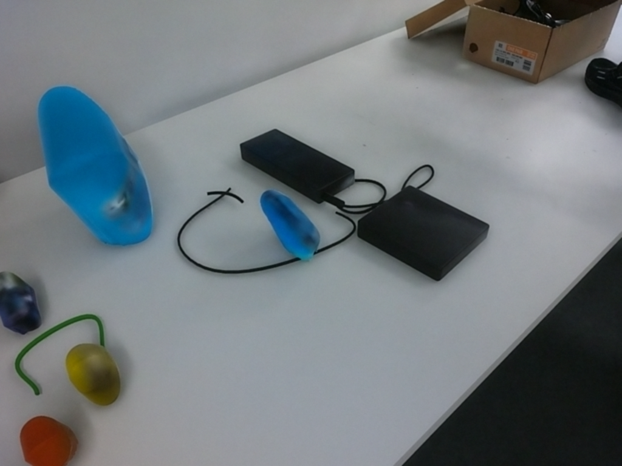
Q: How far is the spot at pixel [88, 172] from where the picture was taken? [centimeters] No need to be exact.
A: 64
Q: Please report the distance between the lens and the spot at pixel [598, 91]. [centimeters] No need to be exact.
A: 111
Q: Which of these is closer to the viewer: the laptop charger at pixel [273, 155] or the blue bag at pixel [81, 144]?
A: blue bag
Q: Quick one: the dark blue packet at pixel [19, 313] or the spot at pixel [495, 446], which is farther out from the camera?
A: spot at pixel [495, 446]
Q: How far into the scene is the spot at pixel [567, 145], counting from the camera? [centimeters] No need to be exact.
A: 97
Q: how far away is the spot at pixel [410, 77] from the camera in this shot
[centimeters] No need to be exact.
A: 120
